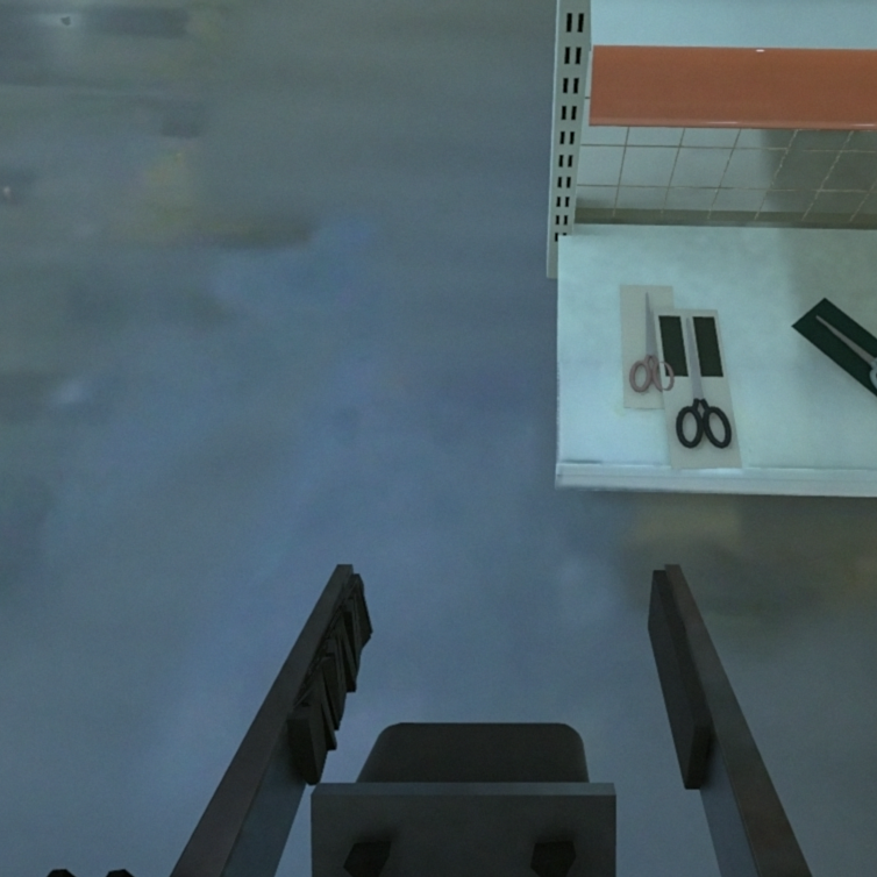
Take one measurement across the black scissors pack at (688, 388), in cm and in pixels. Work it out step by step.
Physical size: about 8.4 cm
Edge pixels: (662, 391), (729, 384)
Size in the image = sqrt((729 - 662)^2 + (391 - 384)^2) = 67 px
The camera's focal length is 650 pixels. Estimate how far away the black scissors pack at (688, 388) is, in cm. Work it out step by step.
Distance from the camera = focal length * physical size / size in the image = 650 * 8.4 / 67 = 81.5 cm
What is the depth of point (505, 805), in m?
0.058
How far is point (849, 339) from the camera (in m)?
0.813
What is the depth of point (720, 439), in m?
0.762
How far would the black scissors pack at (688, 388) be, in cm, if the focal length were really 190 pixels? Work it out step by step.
Distance from the camera = focal length * physical size / size in the image = 190 * 8.4 / 67 = 23.8 cm
